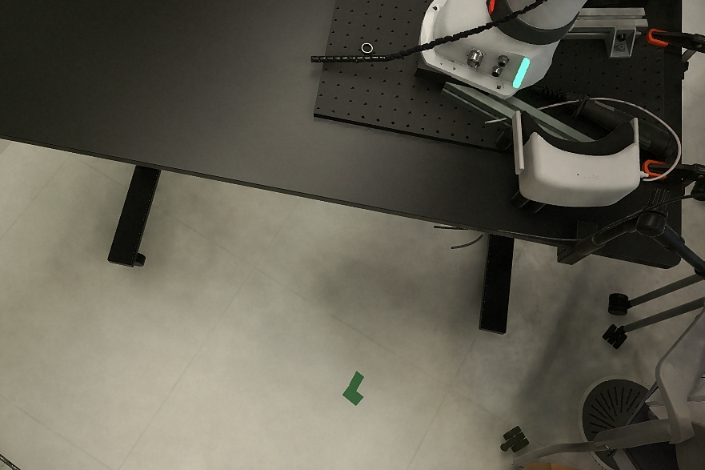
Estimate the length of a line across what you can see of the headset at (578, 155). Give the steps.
Real size ~ 18.4 cm
Opposite edges: (514, 162), (639, 150)
Size in the image = sqrt((639 - 514)**2 + (162 - 150)**2) = 126 px
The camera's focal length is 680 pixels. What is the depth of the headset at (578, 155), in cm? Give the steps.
Distance = focal length * real size / size in the image = 680 * 18.4 / 126 = 99.3 cm
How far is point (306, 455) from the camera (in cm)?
167.8
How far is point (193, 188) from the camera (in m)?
1.88
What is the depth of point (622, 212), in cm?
112.8
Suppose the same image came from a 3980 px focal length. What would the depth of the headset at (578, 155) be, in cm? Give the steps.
Distance = focal length * real size / size in the image = 3980 * 18.4 / 126 = 581.2 cm
